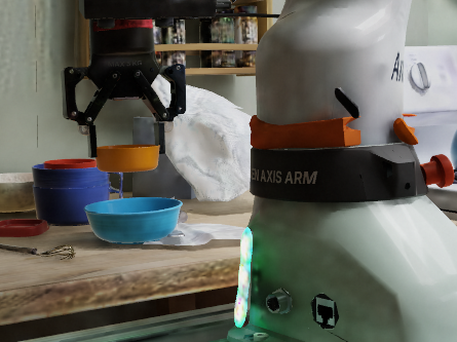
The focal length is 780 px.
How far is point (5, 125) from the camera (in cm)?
126.0
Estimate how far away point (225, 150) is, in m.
1.11
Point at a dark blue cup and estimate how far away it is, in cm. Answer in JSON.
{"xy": [39, 177], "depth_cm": 102.6}
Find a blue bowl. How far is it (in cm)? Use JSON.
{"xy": [112, 228], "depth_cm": 87.3}
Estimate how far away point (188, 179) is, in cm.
112.4
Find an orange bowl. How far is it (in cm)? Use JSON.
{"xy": [132, 153], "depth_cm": 86.1}
